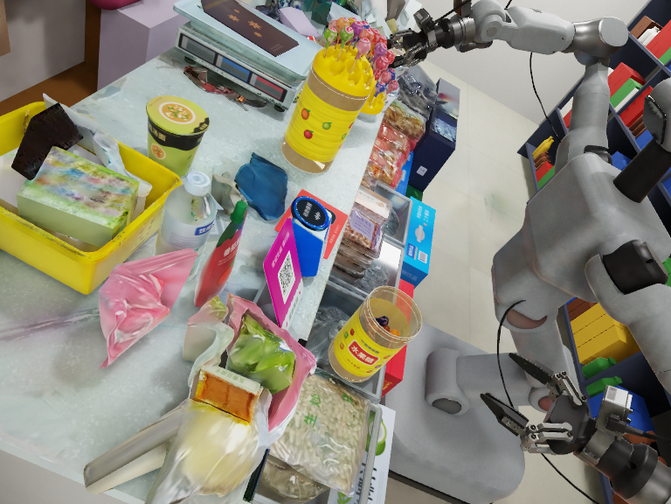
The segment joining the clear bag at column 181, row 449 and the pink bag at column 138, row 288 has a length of 205 millimeters.
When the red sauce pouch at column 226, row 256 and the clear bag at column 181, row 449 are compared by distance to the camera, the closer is the clear bag.
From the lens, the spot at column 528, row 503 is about 1758 millimeters away.
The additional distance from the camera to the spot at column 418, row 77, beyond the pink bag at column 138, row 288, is 1822 millimeters.
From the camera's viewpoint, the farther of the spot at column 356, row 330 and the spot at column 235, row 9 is the spot at column 235, row 9.
